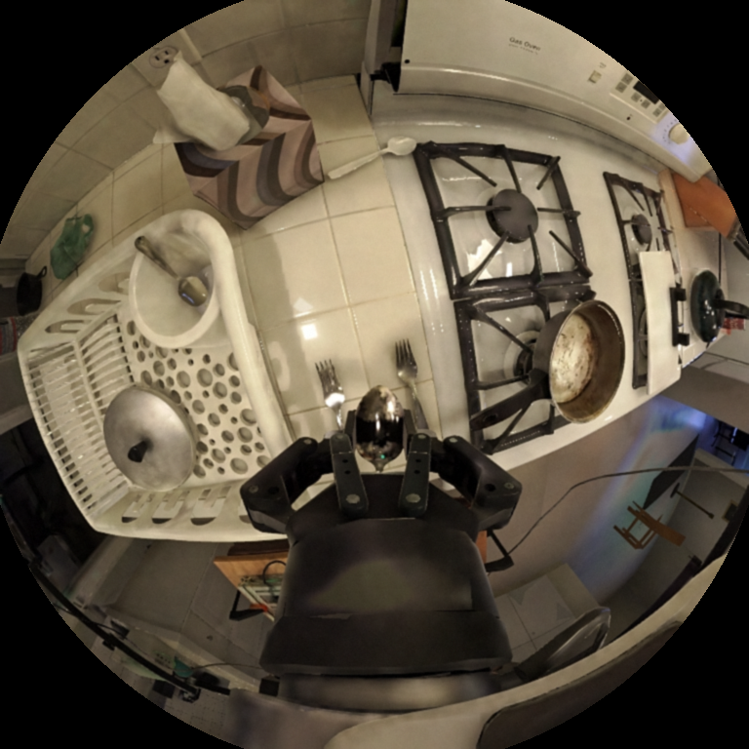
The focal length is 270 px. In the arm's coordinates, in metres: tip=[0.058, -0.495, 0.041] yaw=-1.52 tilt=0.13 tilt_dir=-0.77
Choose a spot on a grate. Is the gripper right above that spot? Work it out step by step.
Grate: at (422, 160)
Spot straight below the gripper: (367, 378)
Error right in the picture ≈ 0.074 m
Error up in the picture ≈ 0.289 m
Picture right, in the arm's axes = (cos(yaw), sin(yaw)) = (cos(-1.52), sin(-1.52)) = (0.051, -0.999)
Picture up, in the arm's axes = (-sin(yaw), cos(yaw)) = (0.999, 0.051)
Move = error right × picture right + error up × picture up = 0.074 × (0.051, -0.999) + 0.289 × (0.999, 0.051) = (0.292, -0.059) m
Target = tip + move = (0.058, -0.495) + (0.292, -0.059) = (0.350, -0.554) m
Length of the move = √(0.292² + (-0.059)²) = 0.298 m
Lined up (within 0.02 m)? 0.298 ≥ 0.02, so no
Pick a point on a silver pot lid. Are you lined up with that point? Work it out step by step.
Silver pot lid: at (133, 434)
Spot straight below the gripper: (367, 378)
Error right in the picture ≈ -0.319 m
Error up in the picture ≈ -0.054 m
Picture right, in the arm's axes = (cos(yaw), sin(yaw)) = (cos(-1.52), sin(-1.52)) = (0.051, -0.999)
Picture up, in the arm's axes = (-sin(yaw), cos(yaw)) = (0.999, 0.051)
Move = error right × picture right + error up × picture up = -0.319 × (0.051, -0.999) + (-0.054) × (0.999, 0.051) = (-0.070, 0.316) m
Target = tip + move = (0.058, -0.495) + (-0.070, 0.316) = (-0.012, -0.179) m
Length of the move = √((-0.070)² + 0.316²) = 0.324 m
Lined up (within 0.02 m)? 0.324 ≥ 0.02, so no
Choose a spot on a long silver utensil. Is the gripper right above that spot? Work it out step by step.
Long silver utensil: at (335, 403)
Spot straight below the gripper: (367, 378)
Error right in the picture ≈ -0.041 m
Error up in the picture ≈ -0.029 m
Picture right, in the arm's axes = (cos(yaw), sin(yaw)) = (cos(-1.52), sin(-1.52)) = (0.051, -0.999)
Picture up, in the arm's axes = (-sin(yaw), cos(yaw)) = (0.999, 0.051)
Move = error right × picture right + error up × picture up = -0.041 × (0.051, -0.999) + (-0.029) × (0.999, 0.051) = (-0.031, 0.039) m
Target = tip + move = (0.058, -0.495) + (-0.031, 0.039) = (0.027, -0.456) m
Length of the move = √((-0.031)² + 0.039²) = 0.050 m
Lined up (within 0.02 m)? 0.050 ≥ 0.02, so no
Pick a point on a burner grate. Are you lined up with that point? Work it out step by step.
Burner grate: at (474, 385)
Spot straight below the gripper: (367, 378)
Error right in the picture ≈ 0.138 m
Error up in the picture ≈ -0.012 m
Picture right, in the arm's axes = (cos(yaw), sin(yaw)) = (cos(-1.52), sin(-1.52)) = (0.051, -0.999)
Picture up, in the arm's axes = (-sin(yaw), cos(yaw)) = (0.999, 0.051)
Move = error right × picture right + error up × picture up = 0.138 × (0.051, -0.999) + (-0.012) × (0.999, 0.051) = (-0.005, -0.138) m
Target = tip + move = (0.058, -0.495) + (-0.005, -0.138) = (0.053, -0.633) m
Length of the move = √((-0.005)² + (-0.138)²) = 0.138 m
Lined up (within 0.02 m)? 0.138 ≥ 0.02, so no
